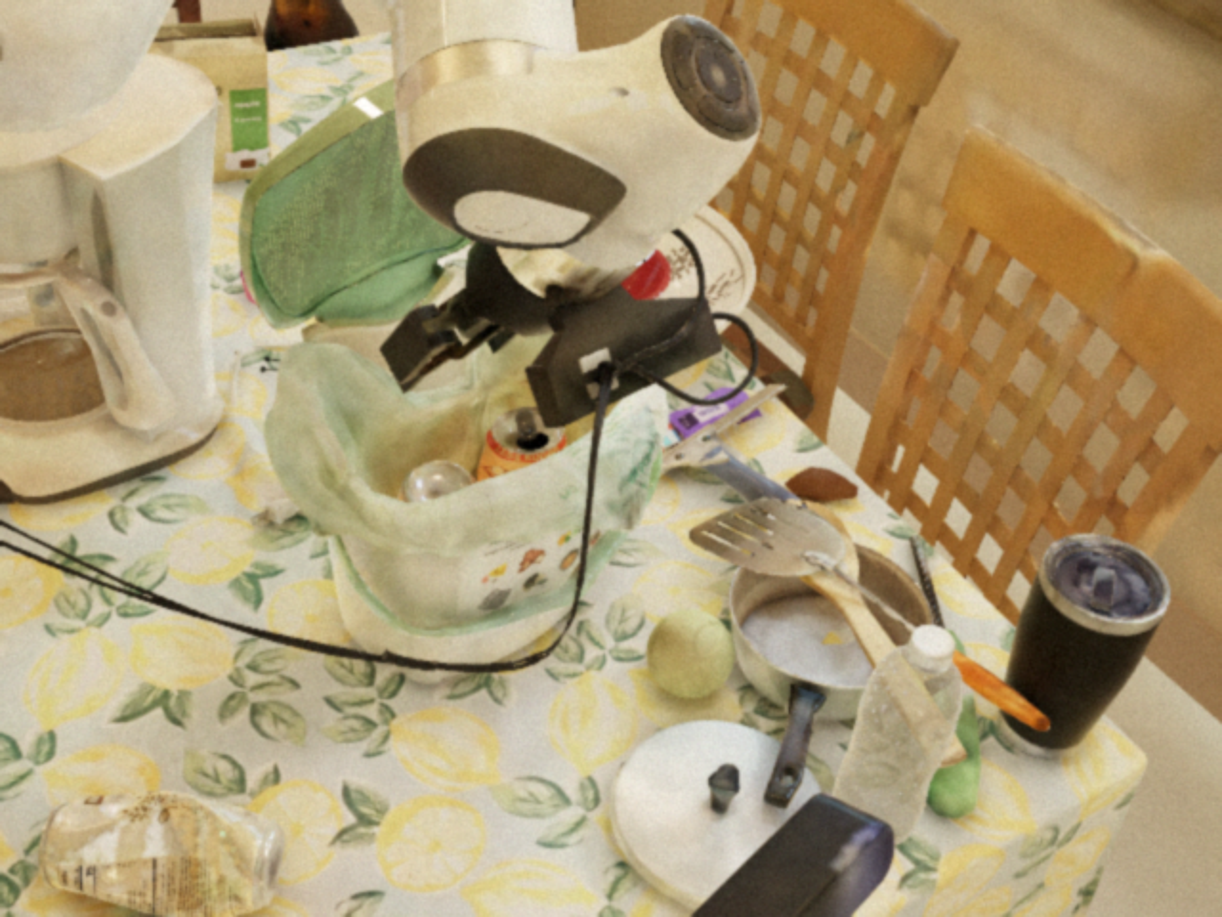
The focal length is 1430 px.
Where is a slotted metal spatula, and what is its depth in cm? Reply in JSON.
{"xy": [799, 535], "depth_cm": 115.7}
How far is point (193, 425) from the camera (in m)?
1.248
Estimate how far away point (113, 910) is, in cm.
92.3
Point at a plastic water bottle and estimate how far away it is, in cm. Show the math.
Pixel: (884, 726)
Edges: (853, 727), (943, 760)
Apparent size = √((943 − 853)² + (760 − 727)²) = 96 px
Physical size ≈ 6.3 cm
Distance = focal length × physical size / apparent size = 1430 × 6.3 / 96 = 93.8 cm
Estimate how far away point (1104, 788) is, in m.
1.073
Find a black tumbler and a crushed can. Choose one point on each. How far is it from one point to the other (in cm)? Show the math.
Black tumbler: at (1072, 642), depth ≈ 99.0 cm
Crushed can: at (199, 847), depth ≈ 90.9 cm
Gap across the image ≈ 59.3 cm
Depth gap = 99.0 − 90.9 = 8.1 cm
Straight-line distance = √(gap across the image² + depth gap²) = √(59.3² + 8.1²) = 59.9 cm
